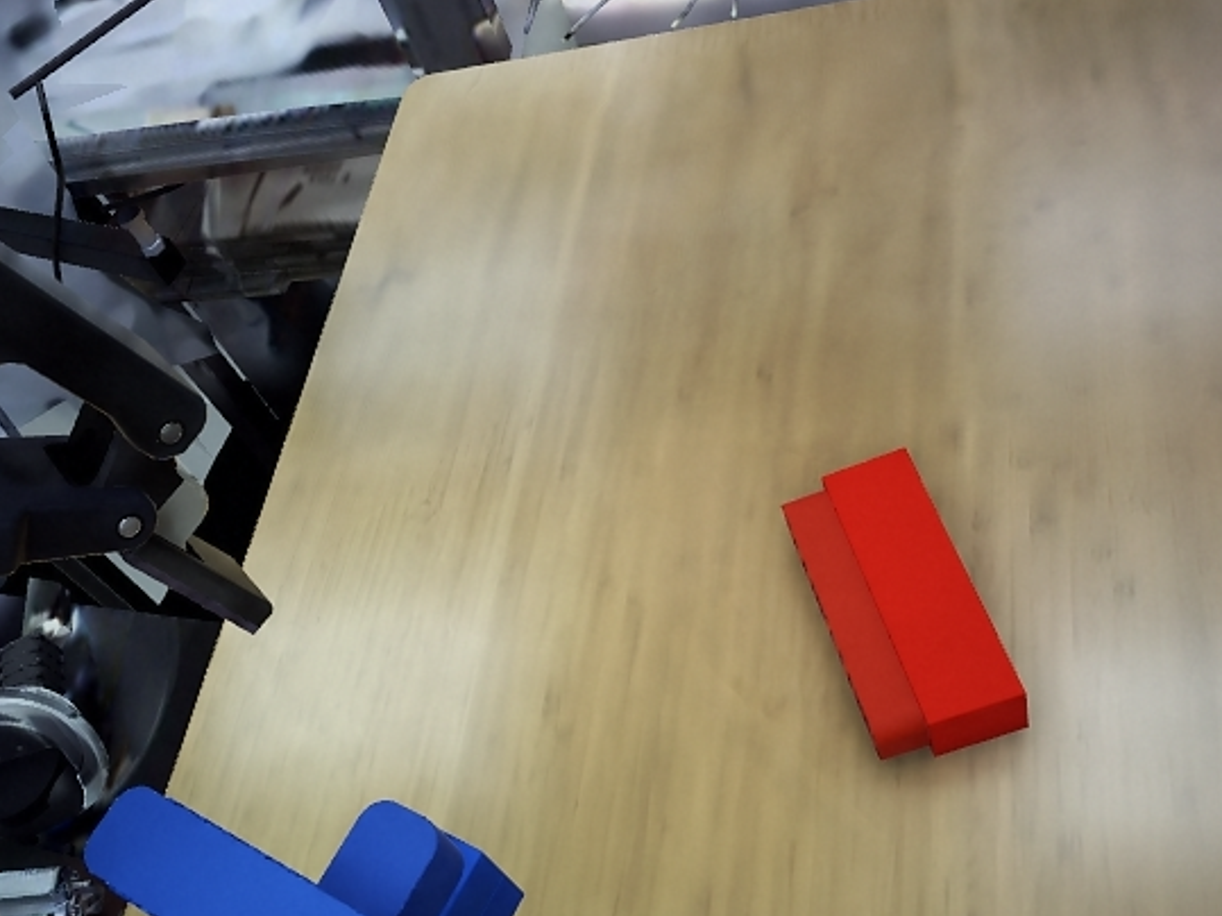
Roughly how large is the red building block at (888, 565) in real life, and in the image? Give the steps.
Physical span ≈ 13.0 cm
Edge pixels: (849, 467), (961, 747)
Span in pixels = √((961 - 849)² + (747 - 467)²) = 302 px
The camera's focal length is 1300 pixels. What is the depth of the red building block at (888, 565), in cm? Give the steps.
Distance = focal length · physical span / span in pixels = 1300 · 13.0 / 302 = 56.0 cm
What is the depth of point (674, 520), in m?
0.63
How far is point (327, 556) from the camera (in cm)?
69.1
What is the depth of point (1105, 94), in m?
0.69
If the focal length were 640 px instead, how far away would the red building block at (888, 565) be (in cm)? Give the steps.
Distance = focal length · physical span / span in pixels = 640 · 13.0 / 302 = 27.5 cm
